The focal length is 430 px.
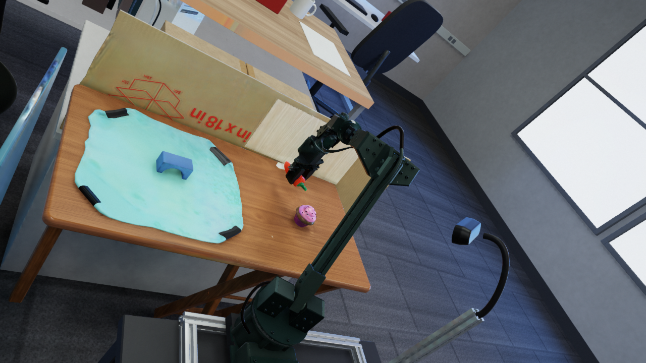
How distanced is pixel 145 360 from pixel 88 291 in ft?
2.736

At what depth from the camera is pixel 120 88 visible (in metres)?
0.848

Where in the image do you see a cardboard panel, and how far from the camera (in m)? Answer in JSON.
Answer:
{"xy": [264, 119], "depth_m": 0.996}

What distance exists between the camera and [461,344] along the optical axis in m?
2.437

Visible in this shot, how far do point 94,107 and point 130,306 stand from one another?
777mm

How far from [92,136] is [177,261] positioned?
0.627 metres

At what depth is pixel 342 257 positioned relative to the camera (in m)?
0.987

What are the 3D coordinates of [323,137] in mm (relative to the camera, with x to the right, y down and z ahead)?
(2, -89, 868)

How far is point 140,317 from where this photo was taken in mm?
633

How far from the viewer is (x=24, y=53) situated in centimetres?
177.3

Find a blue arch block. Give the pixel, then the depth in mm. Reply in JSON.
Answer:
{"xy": [164, 157], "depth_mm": 782}

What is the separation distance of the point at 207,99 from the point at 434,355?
6.074ft

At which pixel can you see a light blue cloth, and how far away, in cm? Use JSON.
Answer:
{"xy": [202, 208], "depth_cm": 79.9}

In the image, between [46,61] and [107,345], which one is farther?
[46,61]

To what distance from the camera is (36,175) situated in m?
1.118

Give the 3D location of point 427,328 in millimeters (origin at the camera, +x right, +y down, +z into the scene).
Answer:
(560, 793, 2317)

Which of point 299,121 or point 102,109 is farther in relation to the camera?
point 299,121

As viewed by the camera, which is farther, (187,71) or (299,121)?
(299,121)

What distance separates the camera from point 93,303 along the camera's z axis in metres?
1.274

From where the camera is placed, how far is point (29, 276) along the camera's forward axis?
108.2 centimetres
